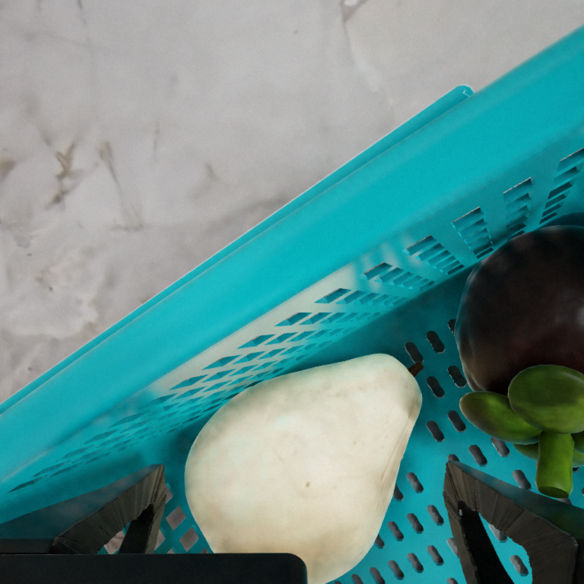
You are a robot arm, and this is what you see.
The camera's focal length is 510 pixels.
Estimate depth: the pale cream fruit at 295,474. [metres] 0.154 m
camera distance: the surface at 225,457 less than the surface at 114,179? yes
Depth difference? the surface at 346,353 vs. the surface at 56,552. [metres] 0.102 m
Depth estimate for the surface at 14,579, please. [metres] 0.090 m
